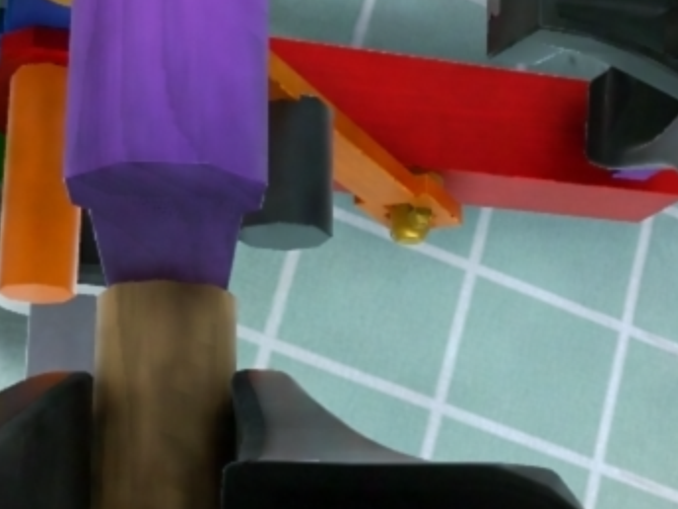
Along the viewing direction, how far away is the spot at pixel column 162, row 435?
~12.2 centimetres

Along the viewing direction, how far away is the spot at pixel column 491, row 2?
~19.1 centimetres

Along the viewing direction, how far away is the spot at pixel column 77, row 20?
~9.8 centimetres

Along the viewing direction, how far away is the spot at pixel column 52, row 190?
~20.3 centimetres

